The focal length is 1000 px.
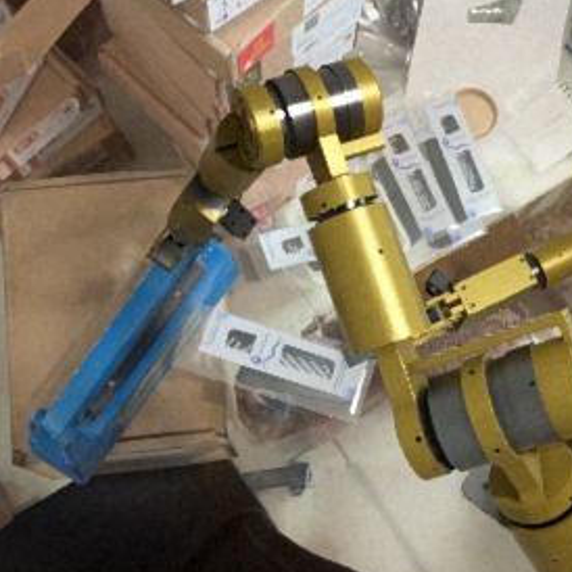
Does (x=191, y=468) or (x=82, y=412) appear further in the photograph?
(x=191, y=468)

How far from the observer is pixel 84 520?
161.4 cm

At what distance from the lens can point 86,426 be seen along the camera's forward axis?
45.72 inches

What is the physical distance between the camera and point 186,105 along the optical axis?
1.214m

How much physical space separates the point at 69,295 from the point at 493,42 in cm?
73.6

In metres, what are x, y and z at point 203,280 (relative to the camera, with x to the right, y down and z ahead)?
(-0.097, -0.005, 1.226)

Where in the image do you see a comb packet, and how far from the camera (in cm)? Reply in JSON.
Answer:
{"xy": [318, 368], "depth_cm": 114.5}

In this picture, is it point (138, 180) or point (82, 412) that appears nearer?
point (82, 412)

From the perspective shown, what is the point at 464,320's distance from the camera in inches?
45.38

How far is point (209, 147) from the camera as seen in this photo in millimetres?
836

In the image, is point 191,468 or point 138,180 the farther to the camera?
point 191,468

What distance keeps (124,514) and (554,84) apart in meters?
0.958

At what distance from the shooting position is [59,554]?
160.0 cm

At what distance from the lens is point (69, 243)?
1318 mm

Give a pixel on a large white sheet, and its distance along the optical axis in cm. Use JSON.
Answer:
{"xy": [493, 51], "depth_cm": 152.8}

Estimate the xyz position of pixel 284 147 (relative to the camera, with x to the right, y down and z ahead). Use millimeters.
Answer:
(1, -104, 772)

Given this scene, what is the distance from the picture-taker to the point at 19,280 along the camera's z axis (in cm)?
130.7

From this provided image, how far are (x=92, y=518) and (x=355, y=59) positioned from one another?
1.058 m

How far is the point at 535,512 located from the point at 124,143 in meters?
0.901
